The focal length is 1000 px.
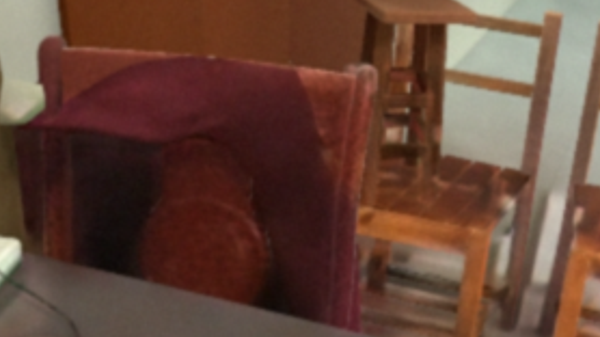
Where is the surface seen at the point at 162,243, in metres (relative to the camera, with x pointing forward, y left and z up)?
(1.327, 0.178, -0.098)

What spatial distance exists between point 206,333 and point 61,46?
0.476m

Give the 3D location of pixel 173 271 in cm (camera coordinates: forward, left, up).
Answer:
(133.6, 16.6, -13.6)

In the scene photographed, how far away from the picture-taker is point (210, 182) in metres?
1.301

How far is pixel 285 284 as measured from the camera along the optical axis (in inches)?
50.97

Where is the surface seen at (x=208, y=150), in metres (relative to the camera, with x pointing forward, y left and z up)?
(1.295, 0.115, 0.022)

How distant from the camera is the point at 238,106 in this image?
124.2 centimetres

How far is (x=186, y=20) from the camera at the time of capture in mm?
1991

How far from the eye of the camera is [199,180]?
1.302m

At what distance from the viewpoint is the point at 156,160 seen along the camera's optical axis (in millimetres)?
1386

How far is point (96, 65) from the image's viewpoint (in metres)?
1.283

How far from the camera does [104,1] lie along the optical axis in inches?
68.10

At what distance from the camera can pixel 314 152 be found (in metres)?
1.236
